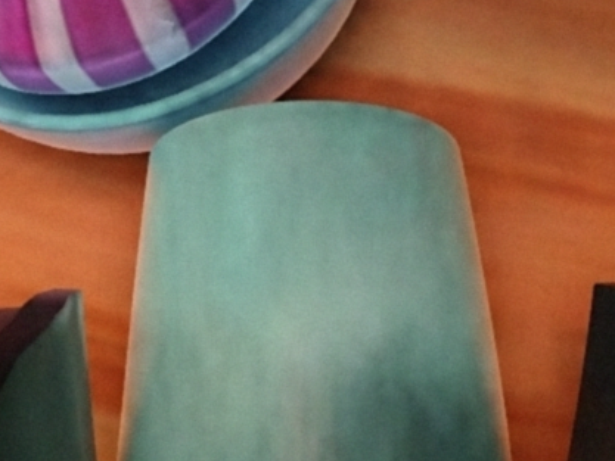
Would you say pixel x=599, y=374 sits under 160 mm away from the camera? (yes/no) Yes.
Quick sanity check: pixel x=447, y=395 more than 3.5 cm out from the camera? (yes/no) Yes.
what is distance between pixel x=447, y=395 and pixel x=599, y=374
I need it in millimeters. 19
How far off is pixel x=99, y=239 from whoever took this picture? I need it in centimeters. 11.1
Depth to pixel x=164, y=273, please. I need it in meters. 0.073
